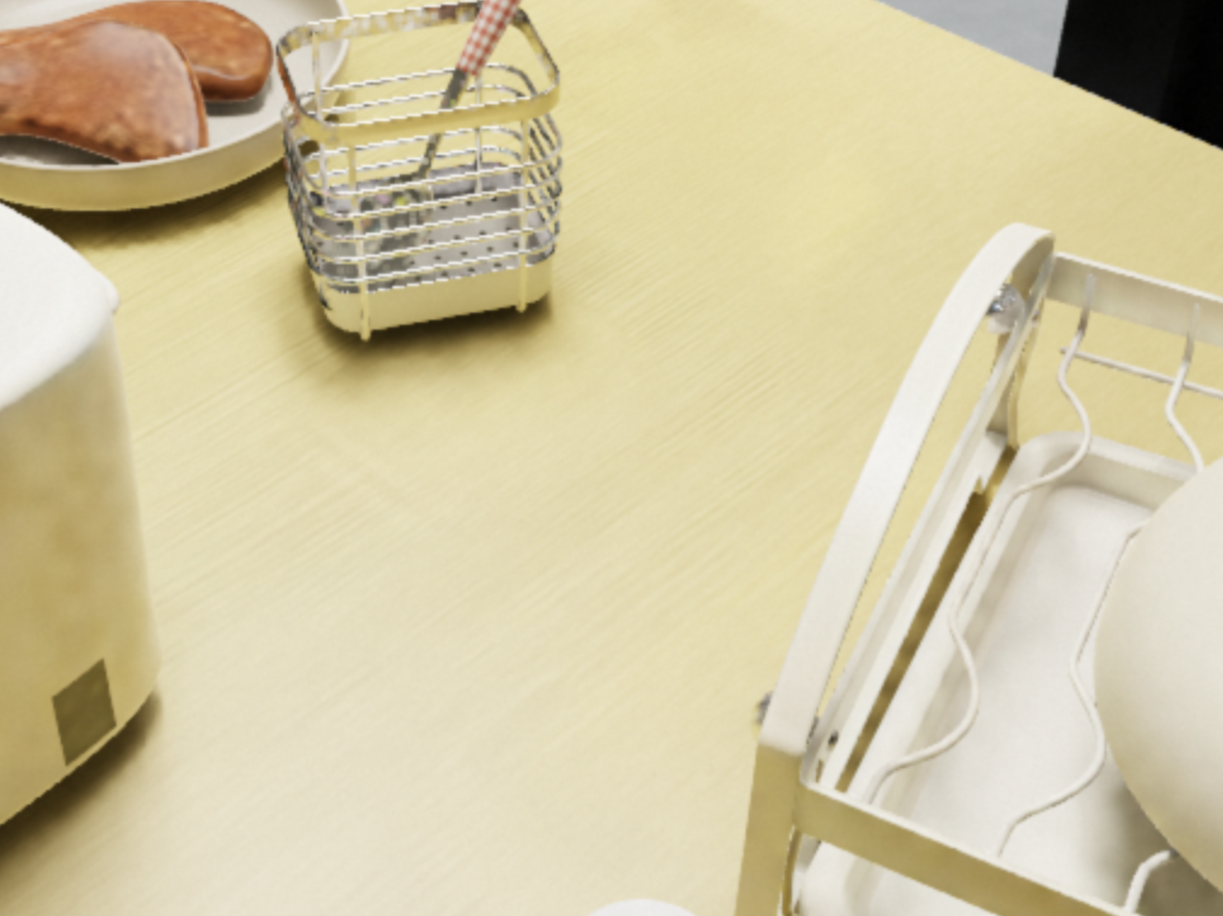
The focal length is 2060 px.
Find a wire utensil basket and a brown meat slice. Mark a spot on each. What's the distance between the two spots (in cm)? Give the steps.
Wire utensil basket: at (507, 250), depth ≈ 83.1 cm
Brown meat slice: at (88, 95), depth ≈ 90.1 cm
Difference in the image plane ≈ 19.3 cm
Depth difference = 90.1 − 83.1 = 7.0 cm
Straight-line distance = √(difference in the image plane² + depth difference²) = √(19.3² + 7.0²) = 20.5 cm
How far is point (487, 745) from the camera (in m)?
0.649
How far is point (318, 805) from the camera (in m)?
0.632
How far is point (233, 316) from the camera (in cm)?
82.4
